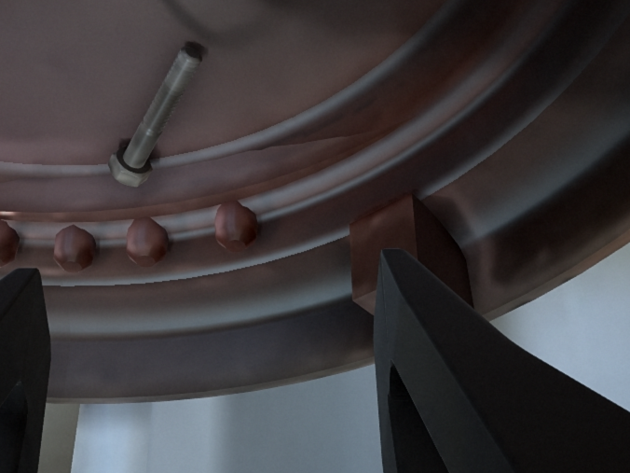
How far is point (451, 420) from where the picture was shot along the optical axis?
3.42 inches

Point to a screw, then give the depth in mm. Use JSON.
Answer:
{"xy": [127, 166], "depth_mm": 195}

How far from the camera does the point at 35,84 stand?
0.619 ft

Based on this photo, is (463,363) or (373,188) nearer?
(463,363)

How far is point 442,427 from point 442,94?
9.7 centimetres

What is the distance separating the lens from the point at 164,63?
185mm

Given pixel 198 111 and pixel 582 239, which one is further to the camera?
pixel 198 111

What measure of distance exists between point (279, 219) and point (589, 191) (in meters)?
0.059

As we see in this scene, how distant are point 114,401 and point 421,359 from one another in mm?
126

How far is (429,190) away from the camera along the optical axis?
18.5cm

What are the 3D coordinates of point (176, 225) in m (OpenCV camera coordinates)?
(-0.028, -0.002, 0.204)

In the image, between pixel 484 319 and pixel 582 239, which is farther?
pixel 582 239

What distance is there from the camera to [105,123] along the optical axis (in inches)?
7.72

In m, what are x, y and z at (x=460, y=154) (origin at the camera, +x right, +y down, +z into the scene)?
(0.025, -0.014, 0.180)

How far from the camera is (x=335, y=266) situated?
201mm

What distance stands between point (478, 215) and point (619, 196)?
0.027 m

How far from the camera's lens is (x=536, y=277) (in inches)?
7.07

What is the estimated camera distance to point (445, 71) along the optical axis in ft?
0.579
